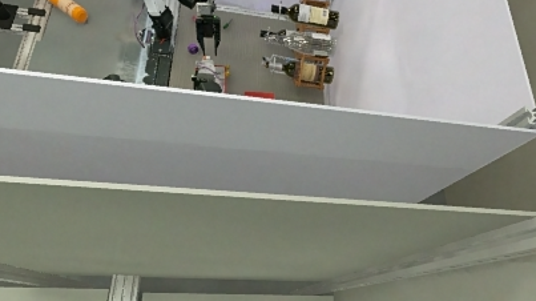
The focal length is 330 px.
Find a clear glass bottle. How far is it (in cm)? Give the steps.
Position in the image: (311, 48)
Edge pixels: (264, 38), (336, 47)
Span in pixels = sqrt((336 - 264)^2 + (47 - 38)^2) = 73 px
Actual span: about 29.3 cm
Depth = focal length * actual span / span in pixels = 330 * 29.3 / 73 = 132.5 cm
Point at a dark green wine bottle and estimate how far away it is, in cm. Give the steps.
Position in the image: (329, 17)
Edge pixels: (280, 10), (338, 21)
Span in pixels = sqrt((338 - 280)^2 + (21 - 10)^2) = 59 px
Actual span: about 25.3 cm
Depth = focal length * actual span / span in pixels = 330 * 25.3 / 59 = 141.5 cm
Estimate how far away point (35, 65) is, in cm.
136.1
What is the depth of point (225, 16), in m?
1.62
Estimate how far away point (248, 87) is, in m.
1.51
